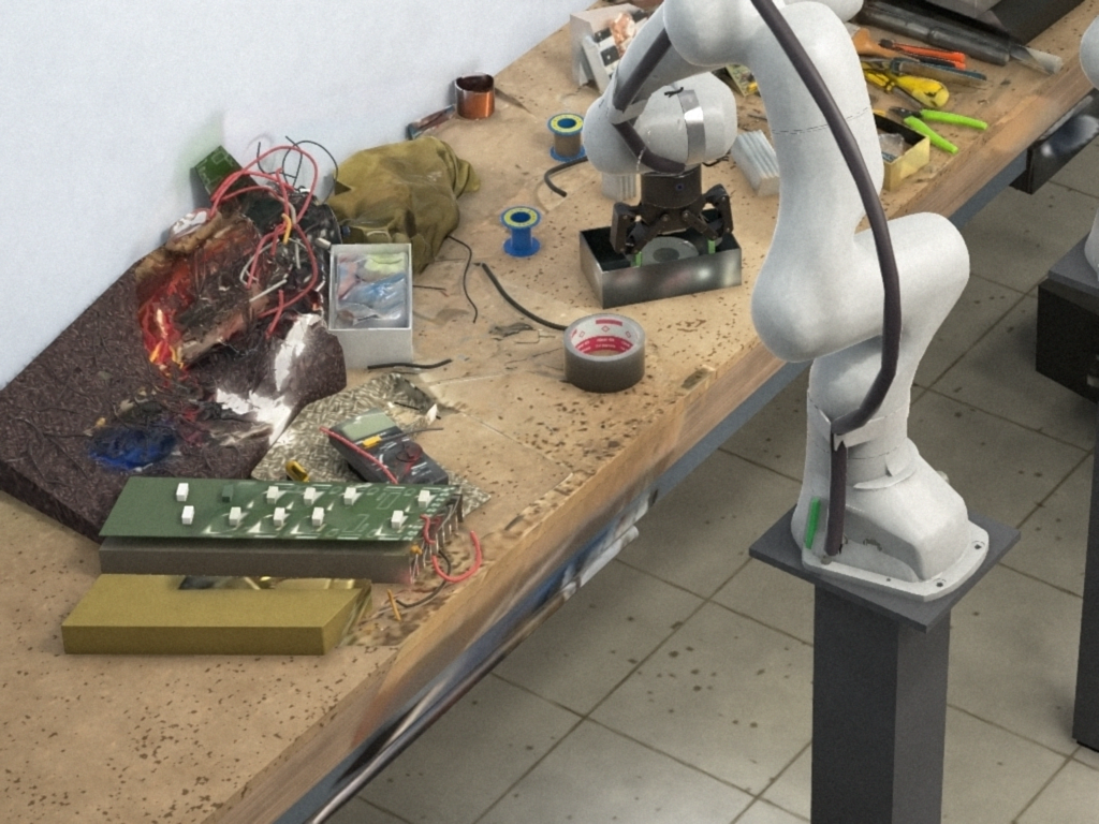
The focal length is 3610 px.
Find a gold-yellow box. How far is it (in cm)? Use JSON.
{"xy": [223, 617], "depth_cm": 395.2}
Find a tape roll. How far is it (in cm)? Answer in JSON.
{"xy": [614, 380], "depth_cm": 431.5}
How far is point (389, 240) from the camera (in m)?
4.495
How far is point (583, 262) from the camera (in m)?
4.515
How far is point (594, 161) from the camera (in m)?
4.226
